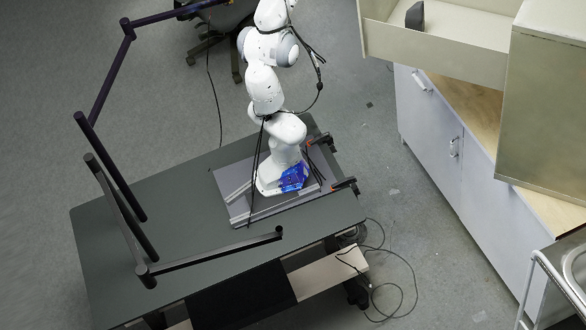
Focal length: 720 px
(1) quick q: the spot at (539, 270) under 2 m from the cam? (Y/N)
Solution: N
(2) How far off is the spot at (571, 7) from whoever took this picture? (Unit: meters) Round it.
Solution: Looking through the camera, the spot at (571, 7) is about 2.0 m away.
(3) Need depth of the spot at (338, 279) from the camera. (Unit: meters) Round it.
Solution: In this image, the depth of the spot at (338, 279) is roughly 3.3 m.
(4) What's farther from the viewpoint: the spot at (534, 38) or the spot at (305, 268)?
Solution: Of the two, the spot at (534, 38) and the spot at (305, 268), the farther is the spot at (305, 268).
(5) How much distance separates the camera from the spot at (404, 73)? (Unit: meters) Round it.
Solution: Relative to the camera, the spot at (404, 73) sits at a depth of 3.3 m.
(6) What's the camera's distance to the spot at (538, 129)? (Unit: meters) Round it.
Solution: The spot at (538, 129) sits 2.3 m from the camera.
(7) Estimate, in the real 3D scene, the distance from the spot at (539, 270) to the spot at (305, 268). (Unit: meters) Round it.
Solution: The actual distance between the spot at (539, 270) and the spot at (305, 268) is close to 1.1 m.
